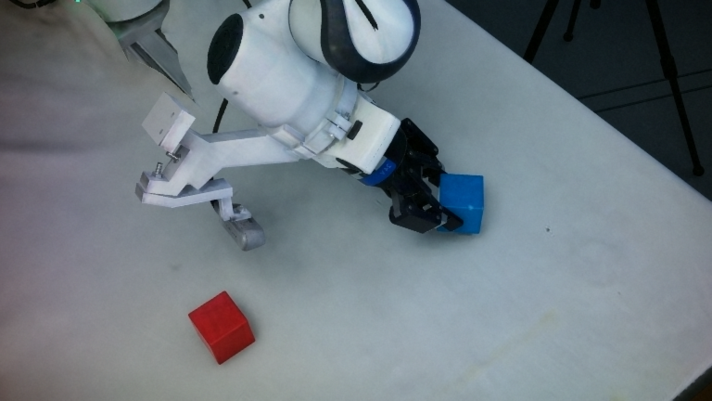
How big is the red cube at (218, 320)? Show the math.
Physical size: about 6.8 cm
Edges: (206, 302), (239, 352)
Apparent size = sqrt((239 - 206)^2 + (352 - 302)^2) = 60 px
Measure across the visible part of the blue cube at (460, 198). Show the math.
Physical size: about 6.8 cm
Edges: (459, 232), (462, 174)
Apparent size = sqrt((462 - 459)^2 + (232 - 174)^2) = 58 px
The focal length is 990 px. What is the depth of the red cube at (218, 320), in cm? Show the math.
Depth = focal length * physical size / apparent size = 990 * 6.8 / 60 = 112.2 cm
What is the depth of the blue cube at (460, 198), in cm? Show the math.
Depth = focal length * physical size / apparent size = 990 * 6.8 / 58 = 116.1 cm
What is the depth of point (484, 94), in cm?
130.0
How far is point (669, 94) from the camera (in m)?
2.222
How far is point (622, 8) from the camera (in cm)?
239.2
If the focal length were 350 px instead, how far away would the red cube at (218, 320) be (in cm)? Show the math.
Depth = focal length * physical size / apparent size = 350 * 6.8 / 60 = 39.7 cm
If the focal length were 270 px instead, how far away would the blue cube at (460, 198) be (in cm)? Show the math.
Depth = focal length * physical size / apparent size = 270 * 6.8 / 58 = 31.7 cm
